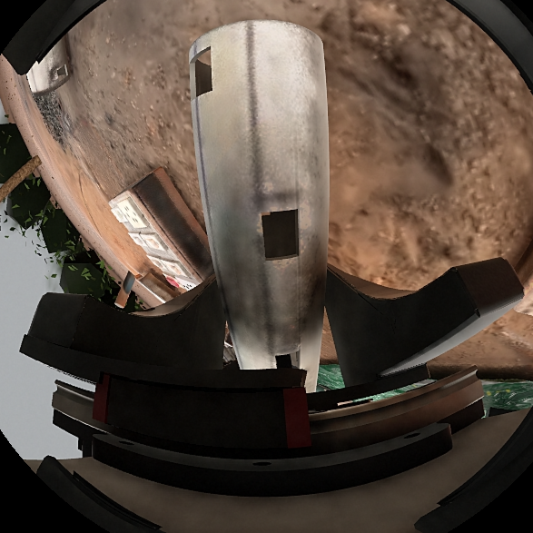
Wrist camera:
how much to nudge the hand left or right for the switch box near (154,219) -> For the switch box near (154,219): 12.5 cm to the left.
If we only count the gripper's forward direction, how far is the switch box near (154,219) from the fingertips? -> Approx. 9.4 cm.
